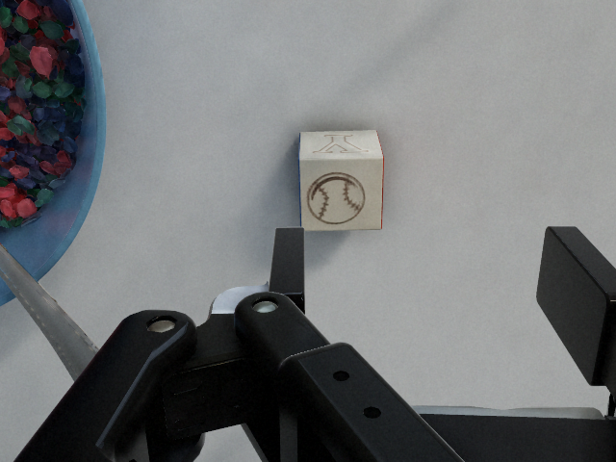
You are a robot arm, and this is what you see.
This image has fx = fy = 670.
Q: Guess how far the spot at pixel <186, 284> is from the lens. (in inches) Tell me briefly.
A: Looks like 11.8 inches.
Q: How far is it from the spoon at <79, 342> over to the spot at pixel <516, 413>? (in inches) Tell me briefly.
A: Straight line: 5.3 inches.
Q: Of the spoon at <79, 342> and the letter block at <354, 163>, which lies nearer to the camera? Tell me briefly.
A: The spoon, it seems.
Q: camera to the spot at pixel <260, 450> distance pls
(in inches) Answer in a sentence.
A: That's 4.8 inches.
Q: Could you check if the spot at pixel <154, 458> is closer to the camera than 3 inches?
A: no
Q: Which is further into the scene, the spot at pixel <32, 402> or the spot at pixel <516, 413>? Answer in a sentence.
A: The spot at pixel <32, 402> is further away.
